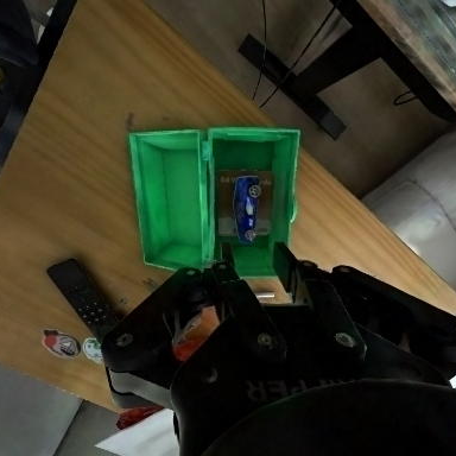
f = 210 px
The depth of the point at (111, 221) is 25.8 centimeters.
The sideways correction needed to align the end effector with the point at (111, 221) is 15.4 centimeters to the left.
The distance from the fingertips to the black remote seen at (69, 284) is 24.5 centimeters.
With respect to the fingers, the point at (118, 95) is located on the left.
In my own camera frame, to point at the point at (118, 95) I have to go up.
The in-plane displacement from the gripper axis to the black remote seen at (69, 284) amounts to 21.4 centimeters to the left and 8.2 centimeters down.
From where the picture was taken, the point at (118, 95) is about 21.6 centimeters away.
